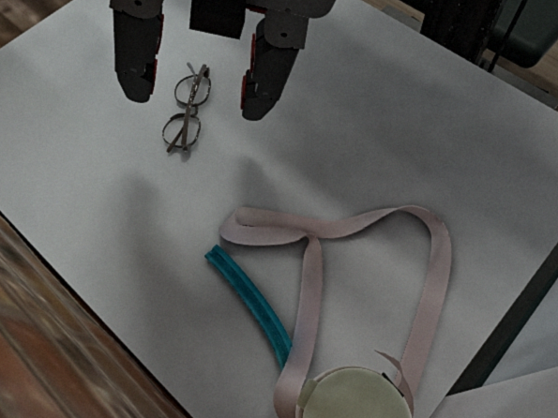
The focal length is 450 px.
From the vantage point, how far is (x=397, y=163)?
0.586m

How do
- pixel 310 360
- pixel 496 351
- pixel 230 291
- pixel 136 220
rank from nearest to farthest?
pixel 310 360 → pixel 230 291 → pixel 136 220 → pixel 496 351

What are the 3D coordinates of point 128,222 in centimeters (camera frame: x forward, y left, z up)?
(57.1, 18.8, -1.7)

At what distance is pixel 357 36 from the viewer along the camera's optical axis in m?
0.692

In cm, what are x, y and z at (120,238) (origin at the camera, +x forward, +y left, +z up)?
(56.1, 19.6, -3.7)

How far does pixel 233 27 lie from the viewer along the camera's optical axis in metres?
0.356

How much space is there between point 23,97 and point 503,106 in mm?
683

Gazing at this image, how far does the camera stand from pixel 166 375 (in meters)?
0.483

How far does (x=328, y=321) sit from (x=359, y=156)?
0.225 meters

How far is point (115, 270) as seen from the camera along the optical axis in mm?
542

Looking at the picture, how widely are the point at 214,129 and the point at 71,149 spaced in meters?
0.196

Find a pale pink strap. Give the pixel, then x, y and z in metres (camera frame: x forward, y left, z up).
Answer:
[289, 228], at (0.544, -0.013, -0.023)

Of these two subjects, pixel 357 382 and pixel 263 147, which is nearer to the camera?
pixel 357 382

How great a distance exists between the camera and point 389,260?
1.729 feet

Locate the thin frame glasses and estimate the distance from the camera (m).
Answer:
(186,129), 0.597 m

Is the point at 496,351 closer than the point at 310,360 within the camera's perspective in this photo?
No

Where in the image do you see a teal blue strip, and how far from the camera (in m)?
[272, 325], 0.493 m

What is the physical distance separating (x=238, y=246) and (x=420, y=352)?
24.1 cm

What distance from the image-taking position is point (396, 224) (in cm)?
54.7

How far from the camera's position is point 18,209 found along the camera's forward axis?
23.19 inches
